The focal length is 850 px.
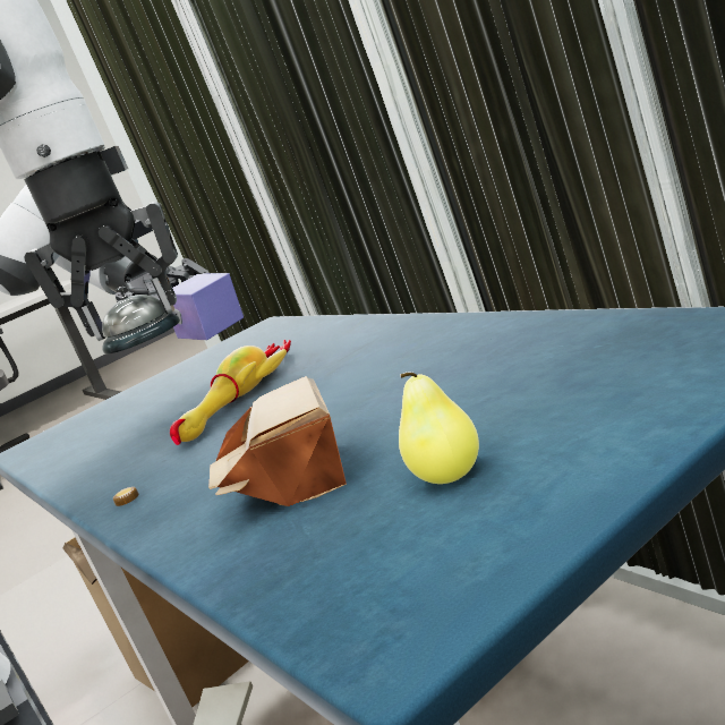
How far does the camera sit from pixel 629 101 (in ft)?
3.568

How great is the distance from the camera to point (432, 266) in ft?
5.324

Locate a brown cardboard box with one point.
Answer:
(276, 434)

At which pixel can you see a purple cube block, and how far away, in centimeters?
(197,305), 114.3 centimeters

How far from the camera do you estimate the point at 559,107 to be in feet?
3.977

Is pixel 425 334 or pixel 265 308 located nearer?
pixel 425 334

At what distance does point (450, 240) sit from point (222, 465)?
76.7cm

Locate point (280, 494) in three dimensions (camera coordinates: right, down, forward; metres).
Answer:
(-0.080, 0.129, 0.830)

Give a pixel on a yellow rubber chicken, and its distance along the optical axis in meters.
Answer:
(253,366), 1.272 meters

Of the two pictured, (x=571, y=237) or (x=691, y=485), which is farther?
(x=571, y=237)

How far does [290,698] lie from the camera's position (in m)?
1.765

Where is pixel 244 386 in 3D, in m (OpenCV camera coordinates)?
(-0.176, 0.036, 1.262)

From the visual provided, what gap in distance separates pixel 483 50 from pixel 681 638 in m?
1.066

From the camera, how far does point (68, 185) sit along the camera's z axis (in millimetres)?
773

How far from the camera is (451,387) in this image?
0.990 meters

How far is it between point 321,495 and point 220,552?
111 millimetres

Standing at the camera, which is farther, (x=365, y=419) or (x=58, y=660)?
(x=58, y=660)

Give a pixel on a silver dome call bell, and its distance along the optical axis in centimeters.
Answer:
[141,327], 82.6 centimeters

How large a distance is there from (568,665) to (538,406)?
35.35 inches

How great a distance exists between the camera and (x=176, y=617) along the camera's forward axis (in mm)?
1832

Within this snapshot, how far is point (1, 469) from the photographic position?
4.678 feet
